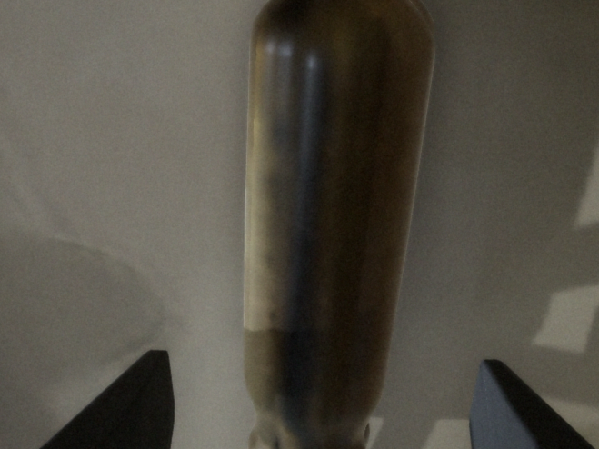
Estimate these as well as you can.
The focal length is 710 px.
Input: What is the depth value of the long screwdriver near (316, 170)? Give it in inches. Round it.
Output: ~3 in
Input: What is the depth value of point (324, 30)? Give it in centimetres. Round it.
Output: ~7 cm
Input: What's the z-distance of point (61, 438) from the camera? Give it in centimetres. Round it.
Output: ~8 cm
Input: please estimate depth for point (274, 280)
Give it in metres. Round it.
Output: ~0.09 m
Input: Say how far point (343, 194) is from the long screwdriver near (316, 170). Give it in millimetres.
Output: ~4 mm
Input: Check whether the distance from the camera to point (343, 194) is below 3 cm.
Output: no
